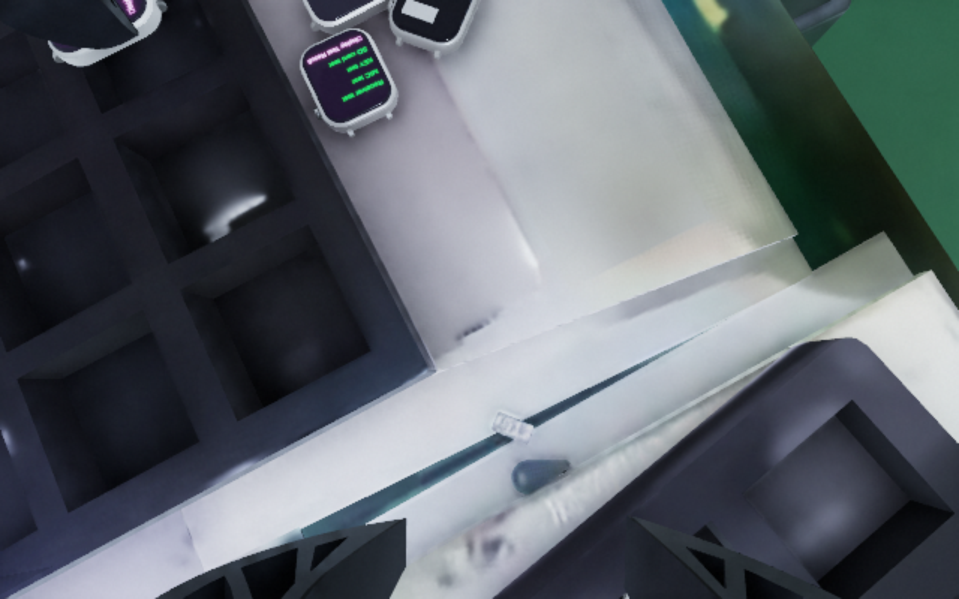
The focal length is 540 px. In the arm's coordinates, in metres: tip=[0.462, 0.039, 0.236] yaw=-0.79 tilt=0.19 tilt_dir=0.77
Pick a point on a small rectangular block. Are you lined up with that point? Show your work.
Small rectangular block: pixel (507, 421)
Where the gripper would land: (506, 453)
Gap right in the image ≈ 0.000 m
Gap up in the image ≈ 0.014 m
Image right, in the arm's axes = (cos(yaw), sin(yaw)) = (cos(-0.79), sin(-0.79)) = (0.704, -0.710)
Image up, in the arm's axes = (-sin(yaw), cos(yaw)) = (0.710, 0.704)
Move = gap right × image right + gap up × image up = 0.000 × (0.704, -0.710) + 0.014 × (0.710, 0.704) = (0.010, 0.010) m
Goal = tip + move = (0.462, 0.039) + (0.010, 0.010) = (0.472, 0.049) m
Distance to move = √(0.010² + 0.010²) = 0.014 m
Lined up (within 0.02 m)? 0.014 < 0.02, so yes
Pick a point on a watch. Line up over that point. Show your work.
Watch: pixel (348, 98)
Where the gripper would land: (506, 453)
Gap right in the image ≈ -0.076 m
Gap up in the image ≈ 0.159 m
Image right, in the arm's axes = (cos(yaw), sin(yaw)) = (cos(-0.79), sin(-0.79)) = (0.704, -0.710)
Image up, in the arm's axes = (-sin(yaw), cos(yaw)) = (0.710, 0.704)
Move = gap right × image right + gap up × image up = -0.076 × (0.704, -0.710) + 0.159 × (0.710, 0.704) = (0.059, 0.166) m
Goal = tip + move = (0.462, 0.039) + (0.059, 0.166) = (0.521, 0.205) m
Distance to move = √(0.059² + 0.166²) = 0.176 m
Lined up before moving (within 0.02 m)? 0.176 ≥ 0.02, so no
